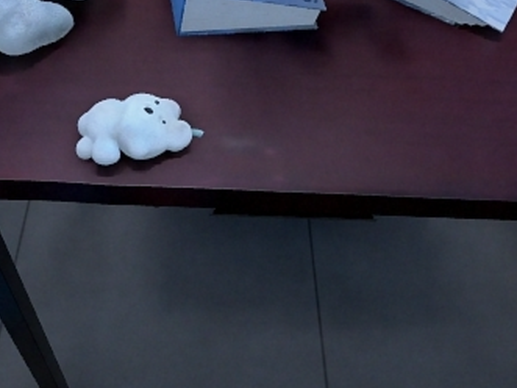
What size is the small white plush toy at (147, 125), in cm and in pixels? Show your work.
True size ≈ 7.2 cm
Edge pixels: (81, 134), (184, 120)
Size in the image = sqrt((184 - 81)^2 + (134 - 120)^2) = 104 px
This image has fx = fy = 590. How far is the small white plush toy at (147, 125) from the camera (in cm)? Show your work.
Distance = focal length * true size / size in the image = 590 * 7.2 / 104 = 40.8 cm
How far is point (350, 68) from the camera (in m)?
0.482
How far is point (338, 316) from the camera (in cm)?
114.8
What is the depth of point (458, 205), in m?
0.416
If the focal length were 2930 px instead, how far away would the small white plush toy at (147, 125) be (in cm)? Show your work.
Distance = focal length * true size / size in the image = 2930 * 7.2 / 104 = 202.8 cm
